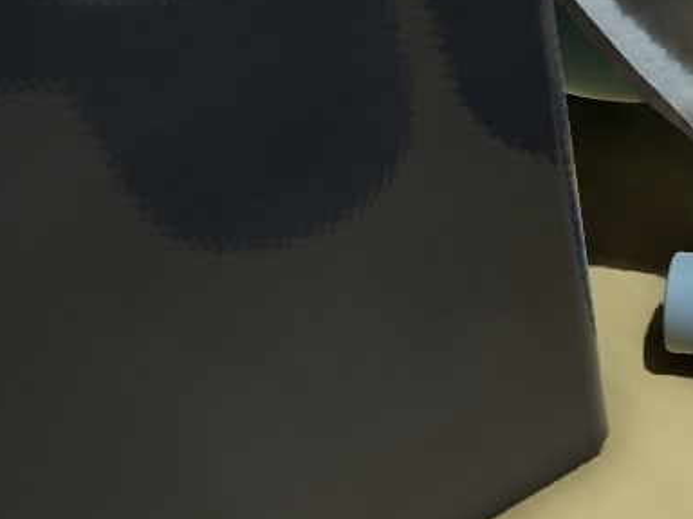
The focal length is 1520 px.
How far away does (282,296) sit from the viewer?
224 millimetres

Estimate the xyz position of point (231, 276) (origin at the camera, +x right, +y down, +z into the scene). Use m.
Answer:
(-0.016, 0.002, 0.216)

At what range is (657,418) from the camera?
0.982ft

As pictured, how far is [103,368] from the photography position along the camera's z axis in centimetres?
21.6

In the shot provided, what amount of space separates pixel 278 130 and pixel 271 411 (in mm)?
56

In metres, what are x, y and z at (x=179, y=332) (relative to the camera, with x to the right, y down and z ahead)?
(-0.024, 0.011, 0.219)

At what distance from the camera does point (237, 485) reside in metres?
0.249

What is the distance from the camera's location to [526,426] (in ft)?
0.912

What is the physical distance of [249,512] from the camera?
0.839 feet

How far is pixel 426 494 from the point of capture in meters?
0.278

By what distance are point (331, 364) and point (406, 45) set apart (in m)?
0.059

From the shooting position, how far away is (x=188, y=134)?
0.195 metres

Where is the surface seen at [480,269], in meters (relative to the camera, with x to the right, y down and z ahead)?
(0.021, 0.002, 0.241)

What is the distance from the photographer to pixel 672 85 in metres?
0.284
